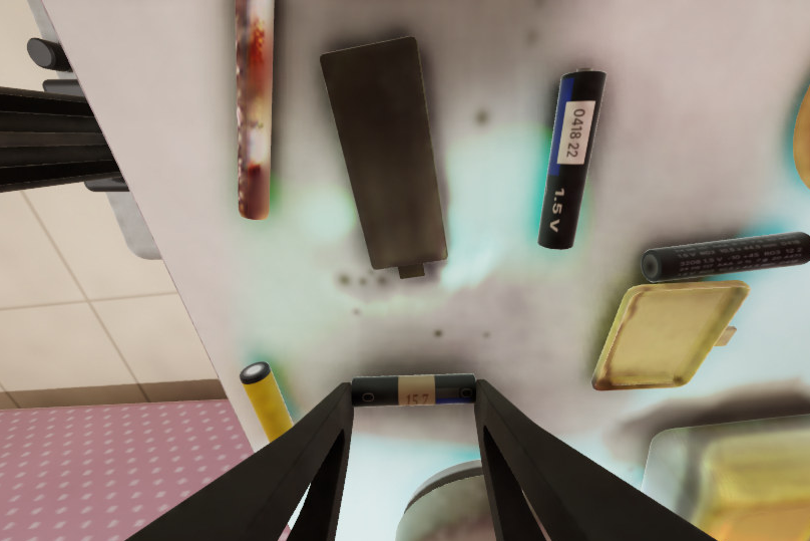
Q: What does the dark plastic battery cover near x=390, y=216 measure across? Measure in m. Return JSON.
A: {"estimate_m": 0.024}
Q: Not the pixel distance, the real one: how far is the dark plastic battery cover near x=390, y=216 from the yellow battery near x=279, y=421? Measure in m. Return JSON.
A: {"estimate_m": 0.089}
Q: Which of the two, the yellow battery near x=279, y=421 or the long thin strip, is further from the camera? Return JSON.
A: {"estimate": "yellow battery"}
